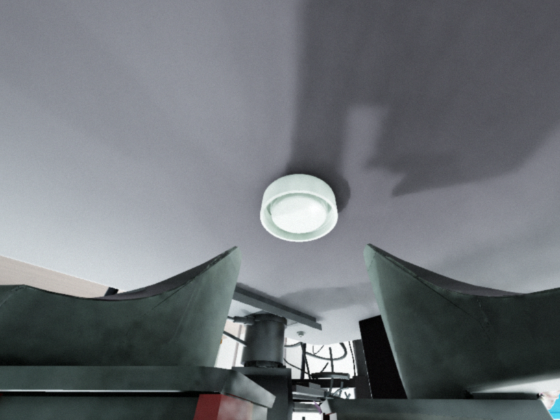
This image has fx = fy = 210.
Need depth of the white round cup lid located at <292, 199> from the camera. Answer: 154 millimetres
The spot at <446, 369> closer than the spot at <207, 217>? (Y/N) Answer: Y
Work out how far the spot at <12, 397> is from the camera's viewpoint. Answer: 30 millimetres
